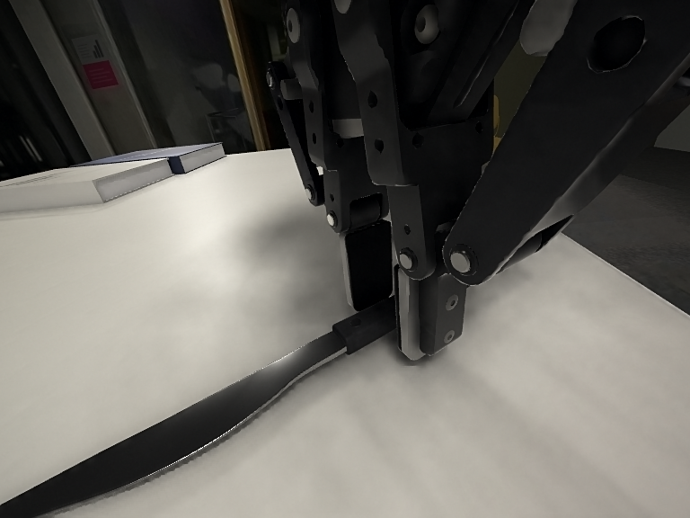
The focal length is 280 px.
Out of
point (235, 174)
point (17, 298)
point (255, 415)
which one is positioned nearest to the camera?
point (255, 415)

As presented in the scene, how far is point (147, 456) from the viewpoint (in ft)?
0.28

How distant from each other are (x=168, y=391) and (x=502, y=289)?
15.6 centimetres

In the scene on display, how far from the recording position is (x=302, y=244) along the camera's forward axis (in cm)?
21.7

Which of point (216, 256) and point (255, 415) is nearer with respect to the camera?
point (255, 415)

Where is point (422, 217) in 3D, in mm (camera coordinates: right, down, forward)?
(19, -10, 67)

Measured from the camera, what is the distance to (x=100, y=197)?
41.1 centimetres

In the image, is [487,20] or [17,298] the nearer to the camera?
[487,20]

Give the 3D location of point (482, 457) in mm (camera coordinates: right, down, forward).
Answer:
(39, 56, 78)

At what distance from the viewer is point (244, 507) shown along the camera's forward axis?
7.5cm

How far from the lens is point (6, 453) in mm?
98

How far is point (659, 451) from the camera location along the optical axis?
7.3cm

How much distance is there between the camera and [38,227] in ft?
1.11

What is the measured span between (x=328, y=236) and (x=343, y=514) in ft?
0.57

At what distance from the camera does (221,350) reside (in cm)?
12.8

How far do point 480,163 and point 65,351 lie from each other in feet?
0.64

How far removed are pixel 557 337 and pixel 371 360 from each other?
0.247ft
